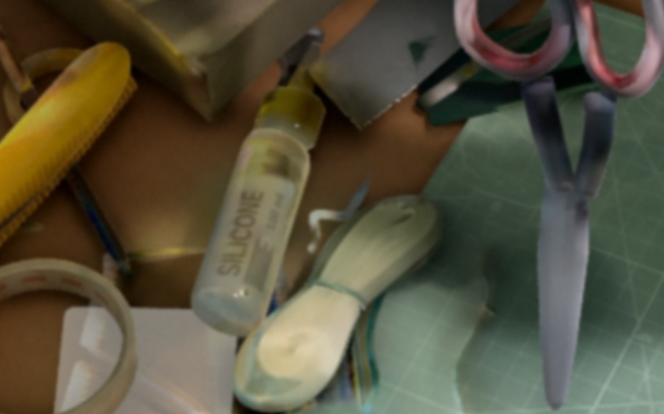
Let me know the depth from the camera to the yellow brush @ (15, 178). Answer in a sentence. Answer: It's roughly 94.0 centimeters from the lens.
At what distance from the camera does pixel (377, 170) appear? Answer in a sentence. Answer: I'd estimate 97.8 centimeters.
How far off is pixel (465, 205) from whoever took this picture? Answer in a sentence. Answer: It's 95.9 centimeters away.
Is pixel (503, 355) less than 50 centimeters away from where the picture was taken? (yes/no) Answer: no
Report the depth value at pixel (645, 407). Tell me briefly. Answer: 89.0 centimeters or so.
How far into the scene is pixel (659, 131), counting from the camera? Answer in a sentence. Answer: The camera is 98.0 centimeters from pixel (659, 131).
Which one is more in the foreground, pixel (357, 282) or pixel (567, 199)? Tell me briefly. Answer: Going with pixel (567, 199).
